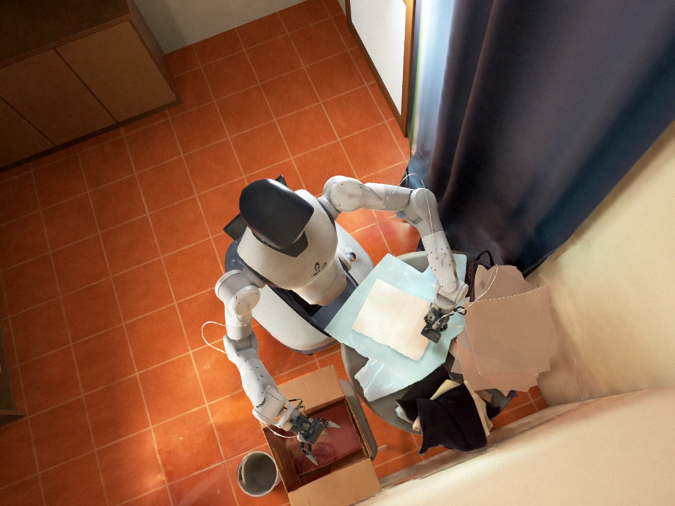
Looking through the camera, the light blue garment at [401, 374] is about 2.0 meters away.
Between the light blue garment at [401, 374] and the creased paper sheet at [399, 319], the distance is 0.2 meters.
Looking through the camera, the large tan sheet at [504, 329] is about 2.0 meters away.
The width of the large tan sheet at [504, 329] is 0.3 meters.
